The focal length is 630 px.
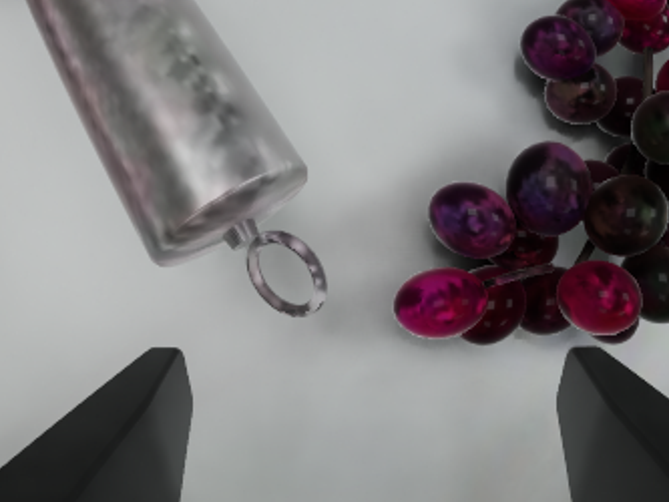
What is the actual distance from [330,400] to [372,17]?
98 millimetres

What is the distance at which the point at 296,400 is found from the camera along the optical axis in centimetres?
14.9

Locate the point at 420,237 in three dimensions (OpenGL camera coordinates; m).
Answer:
(0.022, 0.003, -0.157)

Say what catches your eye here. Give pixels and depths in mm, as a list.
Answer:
- grapes (553,300): 145 mm

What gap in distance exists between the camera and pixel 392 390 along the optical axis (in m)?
0.155

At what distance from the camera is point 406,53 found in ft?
0.514

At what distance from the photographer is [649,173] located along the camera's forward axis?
143 mm

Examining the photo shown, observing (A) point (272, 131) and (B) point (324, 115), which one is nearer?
(A) point (272, 131)

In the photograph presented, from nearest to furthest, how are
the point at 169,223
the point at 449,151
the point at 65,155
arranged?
the point at 169,223, the point at 65,155, the point at 449,151

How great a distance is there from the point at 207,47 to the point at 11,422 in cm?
10.8

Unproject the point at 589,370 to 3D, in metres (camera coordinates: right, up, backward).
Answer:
(0.030, -0.014, -0.069)

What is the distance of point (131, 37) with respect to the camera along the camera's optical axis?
0.215 ft

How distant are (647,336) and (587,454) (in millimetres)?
128

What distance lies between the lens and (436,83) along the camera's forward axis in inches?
6.25

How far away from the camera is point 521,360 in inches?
6.47

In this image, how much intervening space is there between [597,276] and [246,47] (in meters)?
0.097

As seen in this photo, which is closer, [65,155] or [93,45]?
[93,45]

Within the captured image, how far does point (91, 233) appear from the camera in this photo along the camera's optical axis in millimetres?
137
